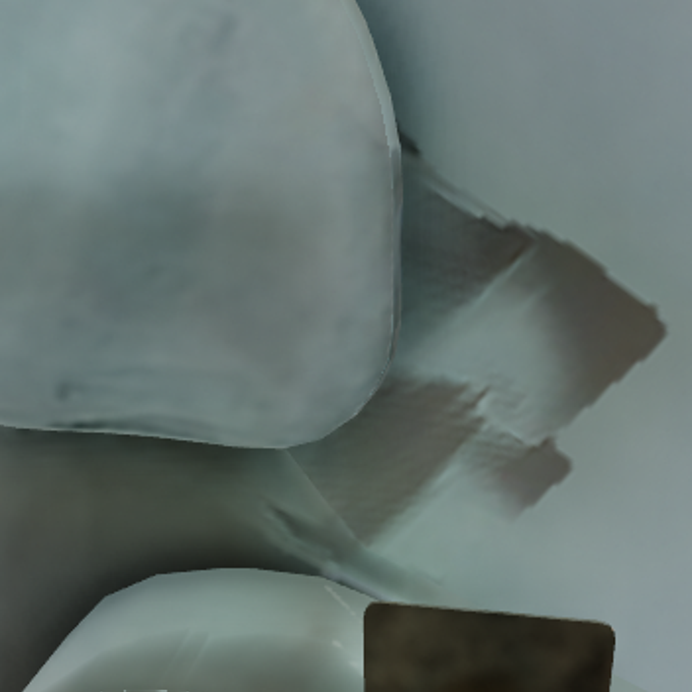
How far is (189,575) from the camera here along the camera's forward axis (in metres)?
0.194

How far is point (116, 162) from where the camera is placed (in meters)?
0.154

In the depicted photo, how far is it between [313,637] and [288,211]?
4.8 cm

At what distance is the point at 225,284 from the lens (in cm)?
16.2

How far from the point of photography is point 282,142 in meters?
0.155

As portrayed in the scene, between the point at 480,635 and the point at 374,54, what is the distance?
6.3 cm

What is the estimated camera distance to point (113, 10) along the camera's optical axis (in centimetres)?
14.8

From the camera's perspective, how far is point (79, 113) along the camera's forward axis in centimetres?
15.2

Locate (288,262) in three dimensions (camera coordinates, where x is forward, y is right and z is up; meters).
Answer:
(0.162, -0.005, 0.008)

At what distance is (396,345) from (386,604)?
0.208ft

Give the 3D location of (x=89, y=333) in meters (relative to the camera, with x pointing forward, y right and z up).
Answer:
(0.166, -0.024, 0.001)

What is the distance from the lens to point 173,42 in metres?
0.150

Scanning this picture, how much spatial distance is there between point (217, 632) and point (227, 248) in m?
0.043

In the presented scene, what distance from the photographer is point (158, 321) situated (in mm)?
164

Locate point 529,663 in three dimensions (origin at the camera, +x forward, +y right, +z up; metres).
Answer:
(0.112, 0.012, -0.021)

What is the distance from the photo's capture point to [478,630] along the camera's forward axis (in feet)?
0.365

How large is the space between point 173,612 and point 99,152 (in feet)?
0.183
